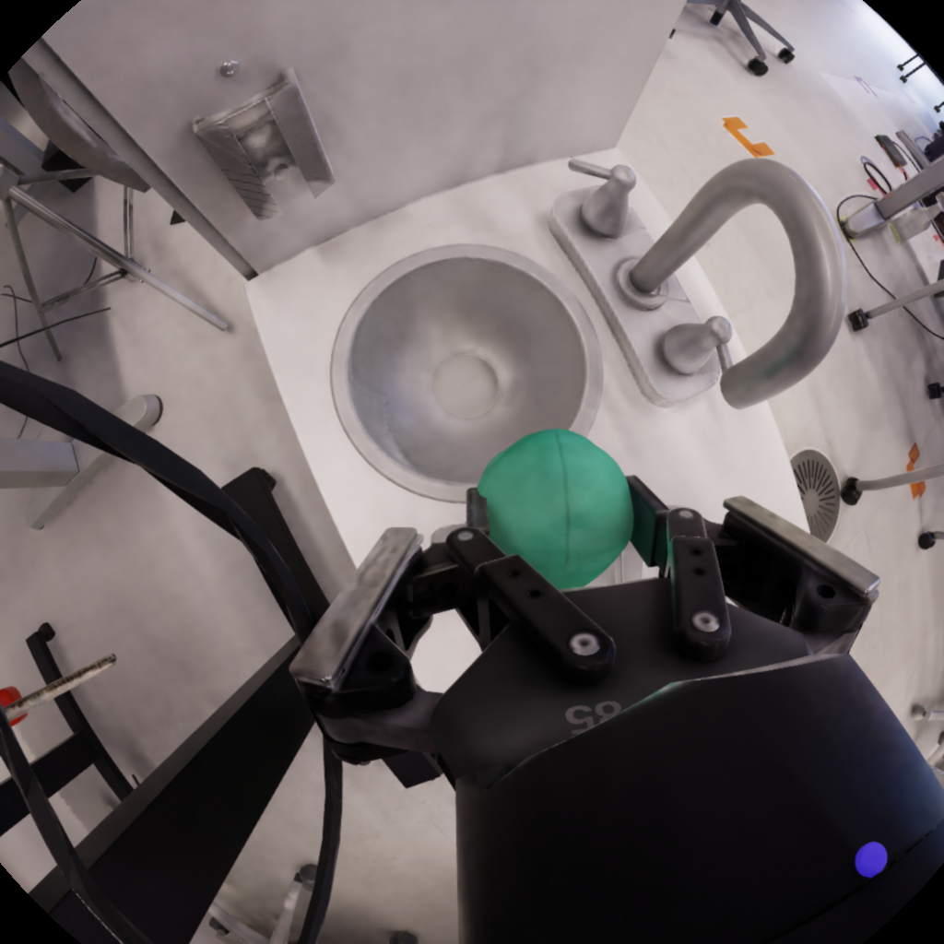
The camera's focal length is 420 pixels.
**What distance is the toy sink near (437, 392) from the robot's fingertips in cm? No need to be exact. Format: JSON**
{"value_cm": 16}

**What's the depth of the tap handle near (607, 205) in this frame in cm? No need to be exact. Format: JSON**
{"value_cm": 20}

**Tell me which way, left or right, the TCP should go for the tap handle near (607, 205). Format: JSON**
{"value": "right"}

